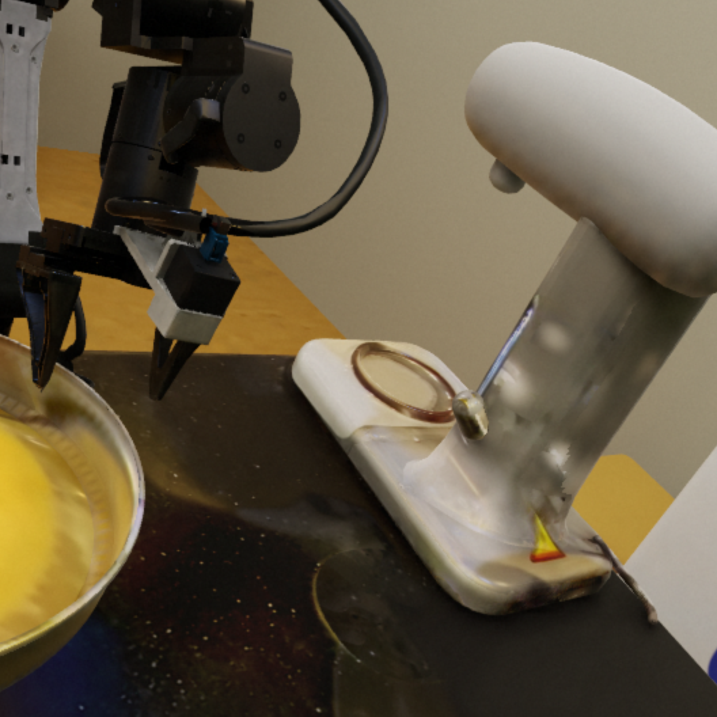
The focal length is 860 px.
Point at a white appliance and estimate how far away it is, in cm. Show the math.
Pixel: (518, 492)
Endpoints: (407, 538), (681, 104)
Size in the image = √((681 - 407)² + (538 - 104)²) = 513 px
Actual size ≈ 48.0 cm
Depth = focal length · actual size / size in the image = 860 · 48.0 / 513 = 80.5 cm
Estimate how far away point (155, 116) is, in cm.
51.9
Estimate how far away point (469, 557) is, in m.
0.826
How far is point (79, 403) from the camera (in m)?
0.621
